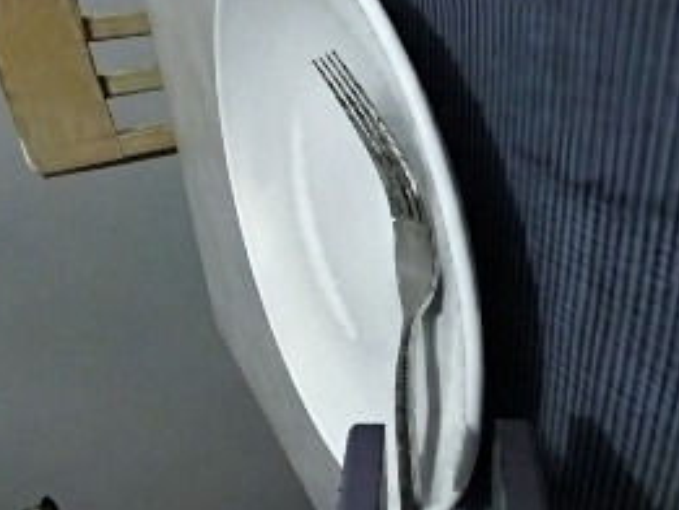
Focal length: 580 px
I'd like to know the distance between the fork at 412,256 and the surface at 53,446. A rough figure will do. Answer: approx. 170 centimeters
Find the difference in distance from the camera, the surface at 110,383 versus the surface at 362,193. A rough figure will do. Answer: approx. 144 centimeters
From this vantage point, how far off is the fork at 412,256? A rough figure will do. Answer: approx. 16 centimeters
